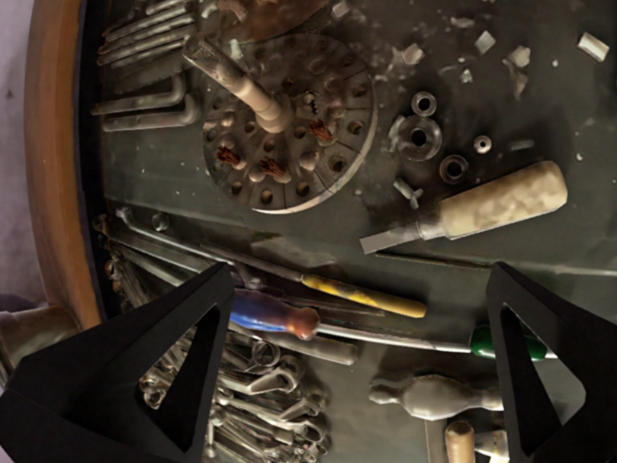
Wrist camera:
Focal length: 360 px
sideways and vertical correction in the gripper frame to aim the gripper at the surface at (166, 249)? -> 8.1 in to the left; 5.6 in down
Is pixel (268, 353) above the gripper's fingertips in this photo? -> no
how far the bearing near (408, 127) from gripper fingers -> 5.6 in
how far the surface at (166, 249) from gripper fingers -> 12.0 in
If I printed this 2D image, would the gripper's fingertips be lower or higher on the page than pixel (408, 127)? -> lower
